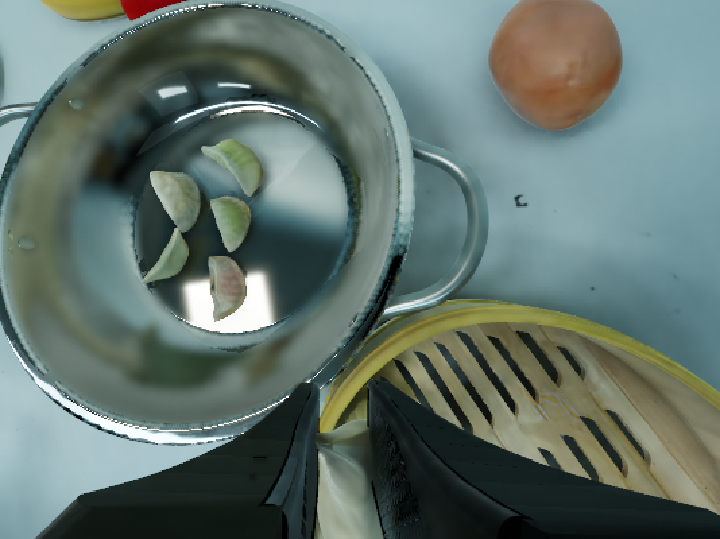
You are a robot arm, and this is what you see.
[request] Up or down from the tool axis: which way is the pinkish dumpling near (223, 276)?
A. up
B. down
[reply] A
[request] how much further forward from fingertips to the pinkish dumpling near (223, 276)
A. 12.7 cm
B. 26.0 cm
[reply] A
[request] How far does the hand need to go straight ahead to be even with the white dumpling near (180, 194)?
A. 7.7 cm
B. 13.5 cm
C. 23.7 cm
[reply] B
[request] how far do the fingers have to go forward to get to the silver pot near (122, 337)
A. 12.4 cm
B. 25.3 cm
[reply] A
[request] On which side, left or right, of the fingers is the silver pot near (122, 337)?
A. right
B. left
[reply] B
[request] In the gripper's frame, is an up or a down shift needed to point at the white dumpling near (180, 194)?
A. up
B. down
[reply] A
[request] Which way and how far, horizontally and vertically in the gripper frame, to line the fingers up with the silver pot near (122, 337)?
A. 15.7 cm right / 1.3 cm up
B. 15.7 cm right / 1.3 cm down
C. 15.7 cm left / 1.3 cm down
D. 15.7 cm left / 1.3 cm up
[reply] C
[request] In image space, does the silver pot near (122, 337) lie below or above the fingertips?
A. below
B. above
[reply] B
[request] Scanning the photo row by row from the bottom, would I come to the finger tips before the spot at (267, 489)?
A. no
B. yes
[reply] A
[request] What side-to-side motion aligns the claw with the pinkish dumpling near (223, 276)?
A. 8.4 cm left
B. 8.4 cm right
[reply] A
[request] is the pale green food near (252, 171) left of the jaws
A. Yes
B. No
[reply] A
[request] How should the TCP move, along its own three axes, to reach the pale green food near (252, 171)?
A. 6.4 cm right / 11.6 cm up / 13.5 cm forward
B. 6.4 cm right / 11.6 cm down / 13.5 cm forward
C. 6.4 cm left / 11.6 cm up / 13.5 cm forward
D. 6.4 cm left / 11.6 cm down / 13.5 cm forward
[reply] C
